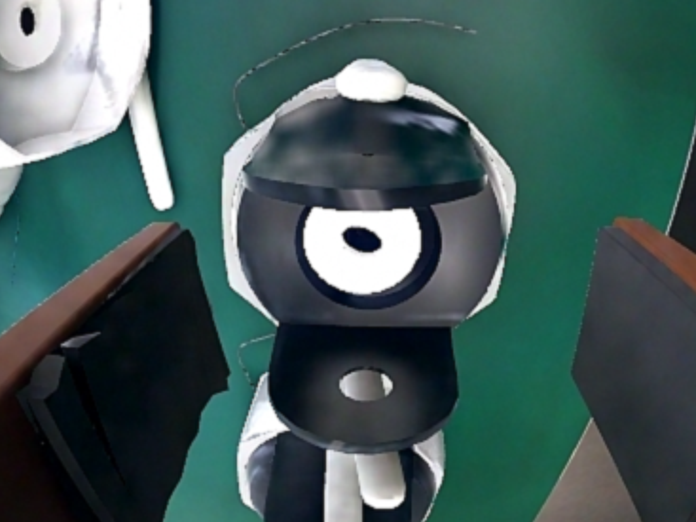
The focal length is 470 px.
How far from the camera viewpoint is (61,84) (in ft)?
0.617

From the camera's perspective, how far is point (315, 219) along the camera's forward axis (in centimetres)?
16.7

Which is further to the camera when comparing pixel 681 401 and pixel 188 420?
pixel 188 420

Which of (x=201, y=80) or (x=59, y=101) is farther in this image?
(x=201, y=80)

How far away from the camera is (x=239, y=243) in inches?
7.04

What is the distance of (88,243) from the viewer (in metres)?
0.267

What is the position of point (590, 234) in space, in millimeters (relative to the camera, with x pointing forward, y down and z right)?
(241, -13, 138)

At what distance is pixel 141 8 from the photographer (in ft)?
0.632

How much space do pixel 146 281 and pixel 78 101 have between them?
0.208m

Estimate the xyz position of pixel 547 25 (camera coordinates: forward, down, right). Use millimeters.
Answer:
(197, -116, 98)

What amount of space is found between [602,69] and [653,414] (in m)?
0.222

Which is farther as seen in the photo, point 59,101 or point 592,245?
point 592,245

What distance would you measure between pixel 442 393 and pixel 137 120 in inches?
7.87

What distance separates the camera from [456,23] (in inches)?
7.92

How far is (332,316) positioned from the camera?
0.189 metres

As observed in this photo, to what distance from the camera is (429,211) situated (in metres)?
0.175

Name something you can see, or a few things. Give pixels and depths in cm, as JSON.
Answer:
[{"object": "white ring", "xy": [338, 261], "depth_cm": 17.4}]

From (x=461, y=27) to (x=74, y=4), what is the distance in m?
0.195
